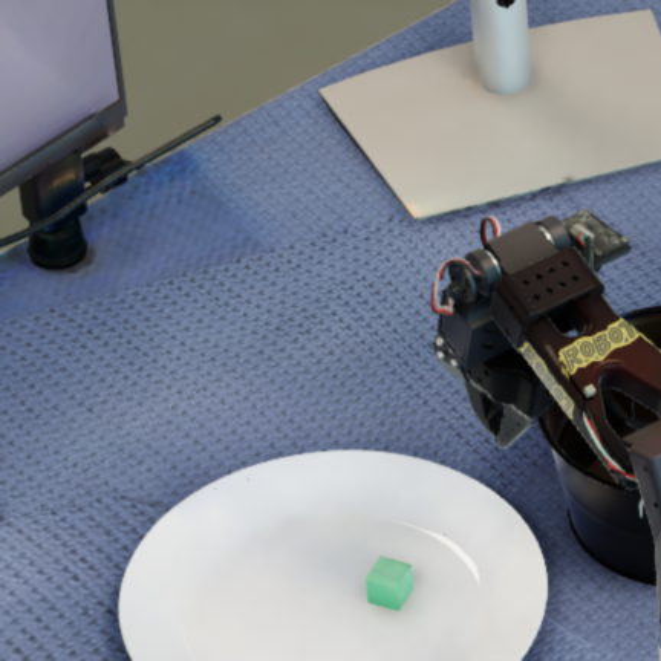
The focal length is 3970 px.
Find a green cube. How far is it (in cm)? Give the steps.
Pixel: (395, 583)
Endpoints: (382, 607), (395, 560)
Span in pixels = √((395 − 382)² + (607 − 560)²) = 49 px
Real span ≈ 2.8 cm
Depth = focal length × real span / span in pixels = 3970 × 2.8 / 49 = 226.9 cm
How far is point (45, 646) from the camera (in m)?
2.270
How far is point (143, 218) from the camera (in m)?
2.573
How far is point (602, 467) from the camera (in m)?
2.369
